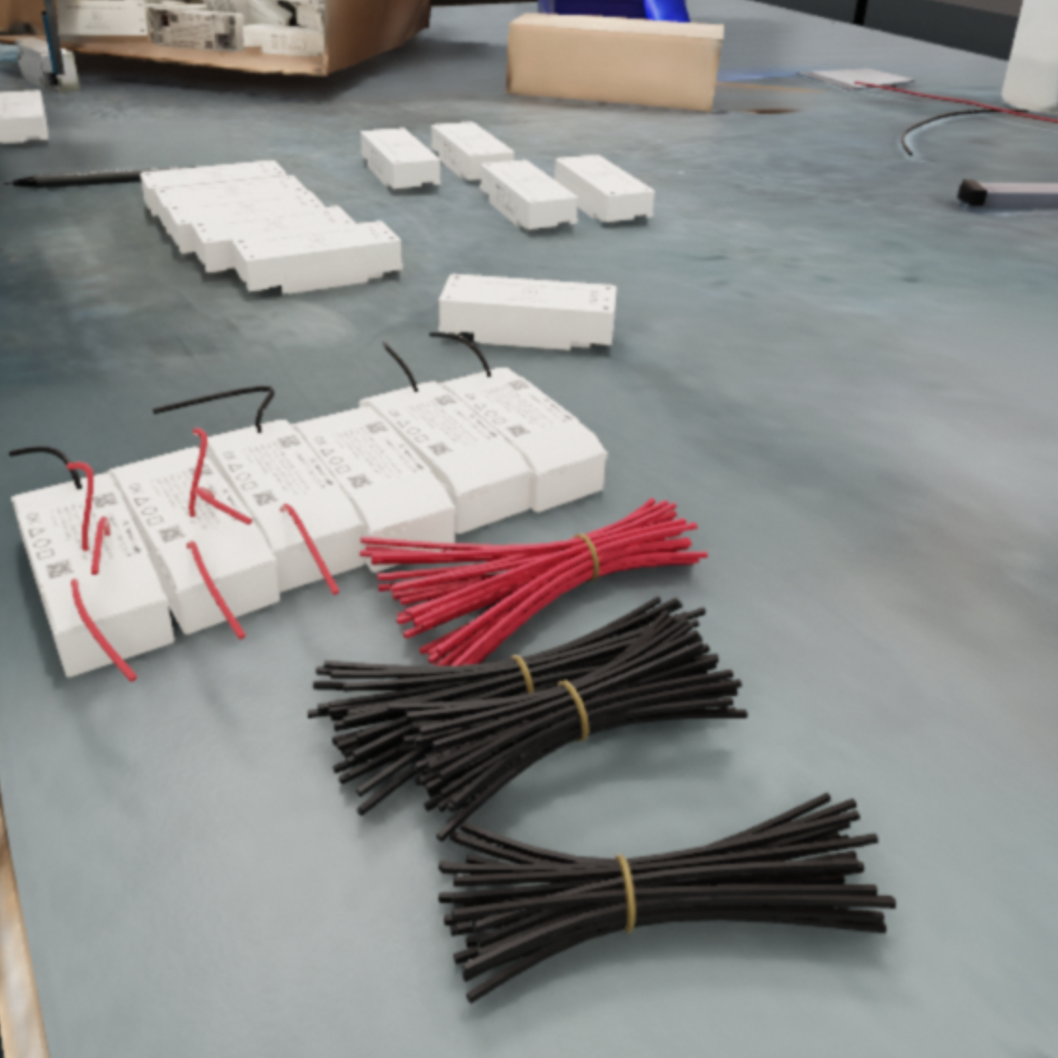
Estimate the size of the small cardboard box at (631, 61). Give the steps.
Physical span ≈ 21.5 cm
Endpoints: (507, 53), (717, 68)
Span in pixels = √((717 - 507)² + (68 - 53)²) = 211 px
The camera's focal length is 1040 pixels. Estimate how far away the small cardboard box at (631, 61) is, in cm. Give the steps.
Distance = focal length × physical span / span in pixels = 1040 × 21.5 / 211 = 106.0 cm
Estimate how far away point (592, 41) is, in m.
1.043
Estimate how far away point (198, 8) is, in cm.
111.6
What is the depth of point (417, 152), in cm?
80.2
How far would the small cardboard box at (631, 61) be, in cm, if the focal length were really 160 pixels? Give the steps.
Distance = focal length × physical span / span in pixels = 160 × 21.5 / 211 = 16.3 cm
